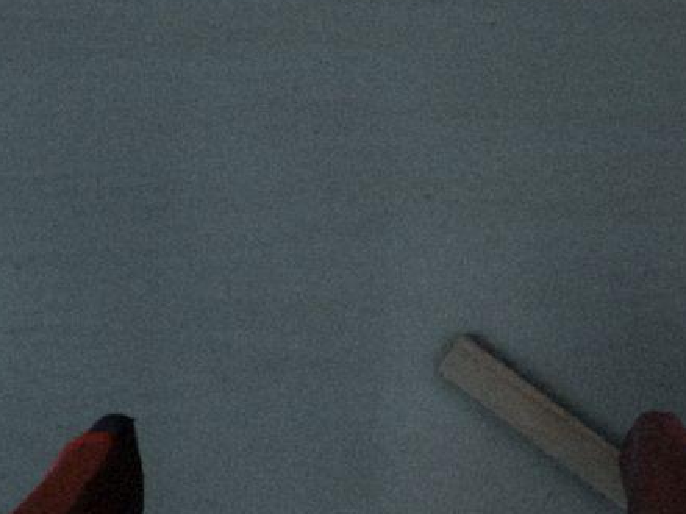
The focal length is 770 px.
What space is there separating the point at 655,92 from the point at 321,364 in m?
0.178

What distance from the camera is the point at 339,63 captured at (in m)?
0.312

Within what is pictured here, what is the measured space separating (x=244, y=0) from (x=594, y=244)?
172 mm

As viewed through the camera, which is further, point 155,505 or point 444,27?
point 444,27

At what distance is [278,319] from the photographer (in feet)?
0.986

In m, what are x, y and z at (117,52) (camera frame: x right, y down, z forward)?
(-0.089, -0.081, 0.306)

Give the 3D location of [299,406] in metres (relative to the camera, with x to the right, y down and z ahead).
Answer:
(-0.017, 0.058, 0.298)

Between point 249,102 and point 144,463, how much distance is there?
0.144 meters

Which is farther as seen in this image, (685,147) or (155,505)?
(685,147)

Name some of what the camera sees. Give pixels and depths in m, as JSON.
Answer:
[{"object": "plain wooden stick", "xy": [547, 436], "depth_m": 0.296}]

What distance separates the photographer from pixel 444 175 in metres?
0.311

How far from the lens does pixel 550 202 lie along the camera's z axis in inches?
12.31

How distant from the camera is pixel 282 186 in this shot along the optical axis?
30.6 centimetres

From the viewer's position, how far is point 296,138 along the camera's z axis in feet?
1.010

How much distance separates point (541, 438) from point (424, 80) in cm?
14.9

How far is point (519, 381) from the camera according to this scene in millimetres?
298

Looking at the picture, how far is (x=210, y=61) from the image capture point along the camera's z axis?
0.308 metres
